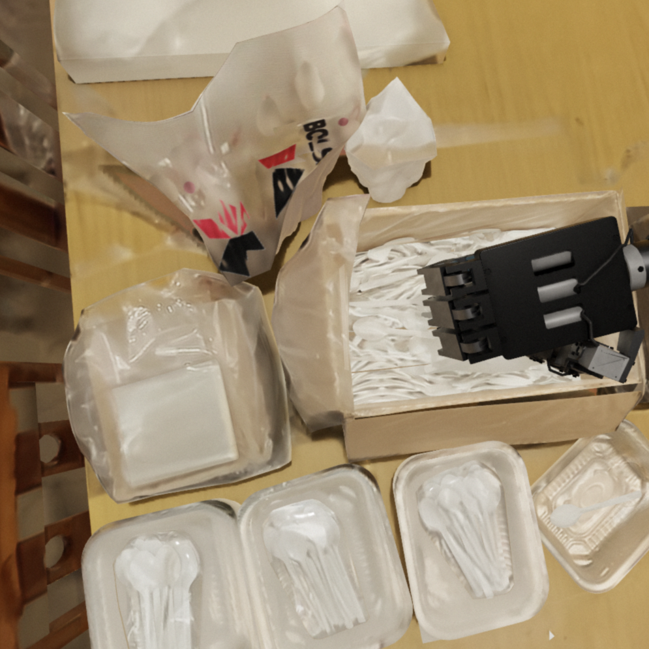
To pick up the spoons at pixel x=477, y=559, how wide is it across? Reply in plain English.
Approximately 8.9cm.
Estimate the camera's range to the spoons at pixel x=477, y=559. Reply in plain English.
It's 54.9cm away.
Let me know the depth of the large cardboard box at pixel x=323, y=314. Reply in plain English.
The camera is 48.6cm from the large cardboard box at pixel x=323, y=314.
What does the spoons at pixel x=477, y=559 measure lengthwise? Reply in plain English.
Approximately 14.0cm.
